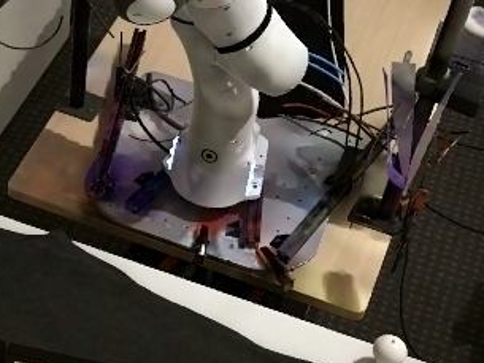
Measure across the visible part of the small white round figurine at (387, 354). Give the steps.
True span ≈ 4.8 cm
Opposite edges: (372, 354), (407, 354)
Apparent span = 407 - 372 = 35 px
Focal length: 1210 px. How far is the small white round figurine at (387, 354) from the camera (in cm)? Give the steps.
Depth = focal length × true span / apparent span = 1210 × 4.8 / 35 = 165.9 cm
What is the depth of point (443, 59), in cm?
194.6
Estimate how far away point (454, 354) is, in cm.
296.8
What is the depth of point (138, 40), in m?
2.49
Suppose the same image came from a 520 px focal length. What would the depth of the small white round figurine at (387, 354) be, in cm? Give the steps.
Depth = focal length × true span / apparent span = 520 × 4.8 / 35 = 71.3 cm
